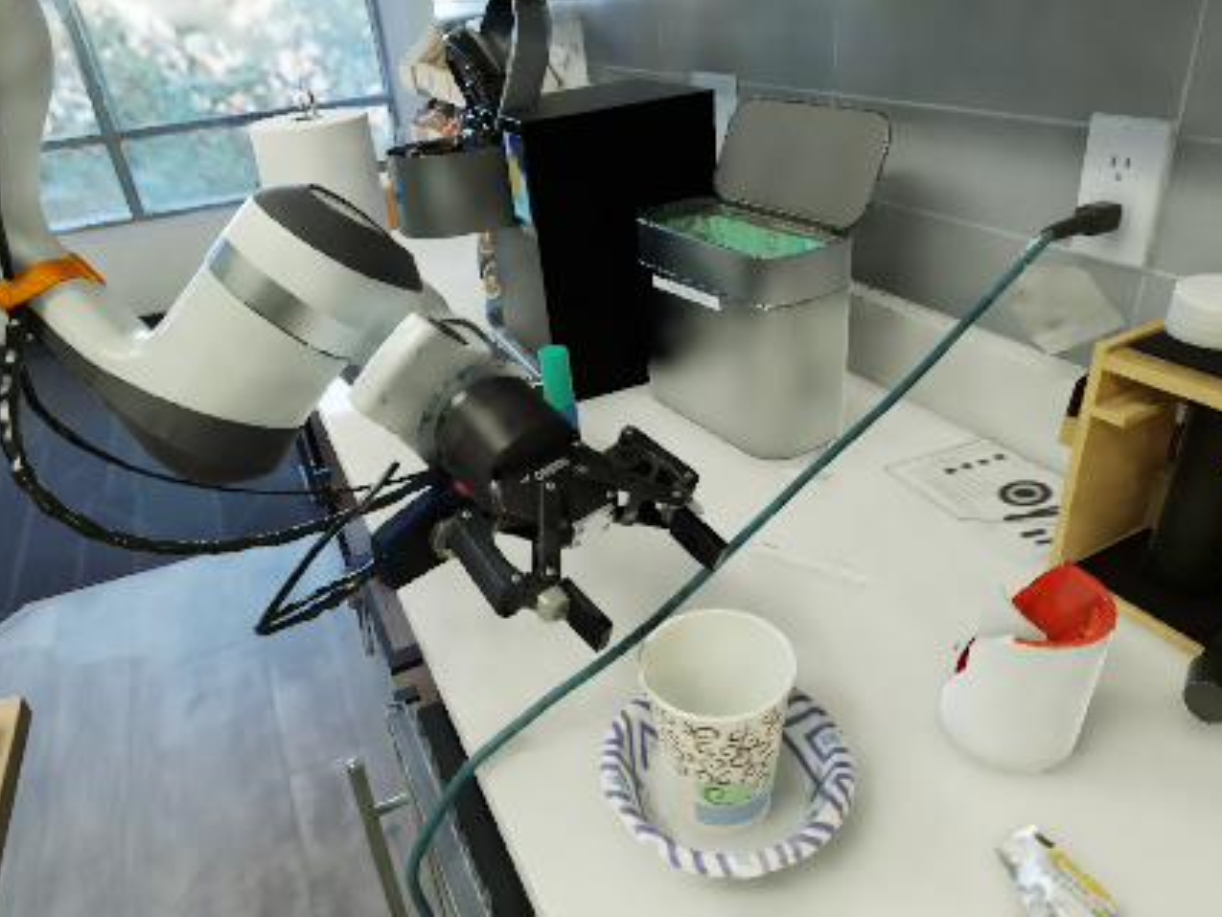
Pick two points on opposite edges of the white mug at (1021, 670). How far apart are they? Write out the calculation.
Physical size: about 13.1 cm
Edges: (989, 764), (1059, 563)
Apparent size = sqrt((1059 - 989)^2 + (764 - 563)^2) = 213 px
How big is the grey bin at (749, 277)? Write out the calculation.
Physical size: about 36.3 cm
Edges: (720, 436), (777, 98)
Apparent size = sqrt((777 - 720)^2 + (436 - 98)^2) = 343 px
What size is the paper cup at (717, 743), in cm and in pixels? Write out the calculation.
Physical size: about 13.0 cm
Edges: (717, 610), (717, 835)
Apparent size = 835 - 610 = 225 px
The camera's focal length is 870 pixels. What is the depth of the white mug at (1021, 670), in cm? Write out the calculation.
Depth = focal length * physical size / apparent size = 870 * 13.1 / 213 = 53.5 cm
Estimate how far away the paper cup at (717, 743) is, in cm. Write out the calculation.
Depth = focal length * physical size / apparent size = 870 * 13.0 / 225 = 50.3 cm
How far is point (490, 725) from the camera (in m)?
0.606
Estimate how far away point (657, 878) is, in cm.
49.4
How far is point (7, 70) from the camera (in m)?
0.456
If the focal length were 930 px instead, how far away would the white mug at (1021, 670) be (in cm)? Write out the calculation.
Depth = focal length * physical size / apparent size = 930 * 13.1 / 213 = 57.2 cm
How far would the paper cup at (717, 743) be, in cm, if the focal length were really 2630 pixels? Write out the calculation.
Depth = focal length * physical size / apparent size = 2630 * 13.0 / 225 = 152.0 cm
